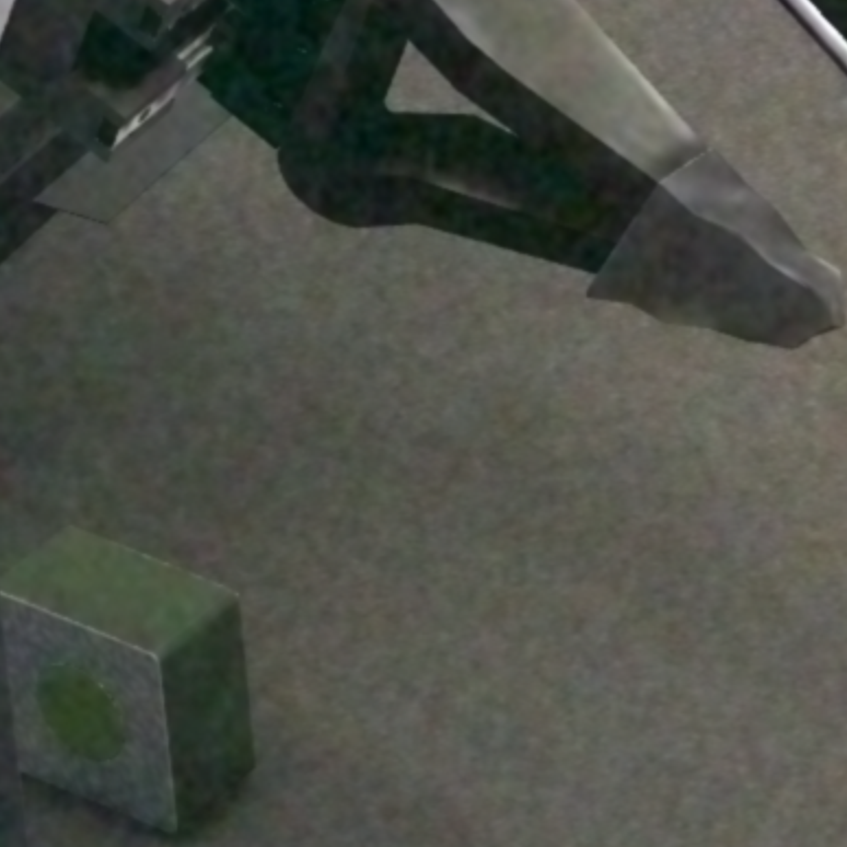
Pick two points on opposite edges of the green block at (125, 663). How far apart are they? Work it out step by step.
Actual size ~ 4.6 cm
Edge pixels: (113, 540), (141, 820)
Size in the image = sqrt((141 - 113)**2 + (820 - 540)**2) = 281 px
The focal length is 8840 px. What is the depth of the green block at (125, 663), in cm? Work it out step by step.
Distance from the camera = focal length * actual size / size in the image = 8840 * 4.6 / 281 = 144.7 cm
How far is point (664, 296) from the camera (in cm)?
124.6
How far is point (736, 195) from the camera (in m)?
1.240
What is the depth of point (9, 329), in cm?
157.6
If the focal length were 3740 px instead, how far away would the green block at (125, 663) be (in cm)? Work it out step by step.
Distance from the camera = focal length * actual size / size in the image = 3740 * 4.6 / 281 = 61.2 cm
